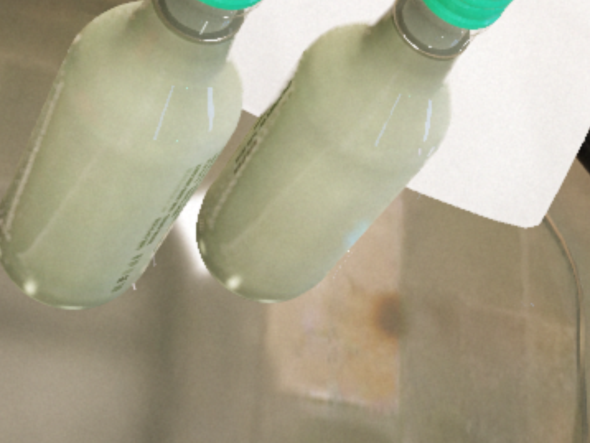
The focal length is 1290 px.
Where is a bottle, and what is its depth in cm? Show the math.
Location: (109, 163)
Edges: (47, 95), (204, 178)
Span in pixels = √((204 - 47)² + (178 - 95)²) = 178 px
Real span ≈ 4.6 cm
Depth = focal length · real span / span in pixels = 1290 · 4.6 / 178 = 33.3 cm
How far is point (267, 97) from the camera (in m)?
0.476
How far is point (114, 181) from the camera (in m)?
0.333
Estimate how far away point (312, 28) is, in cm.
49.9
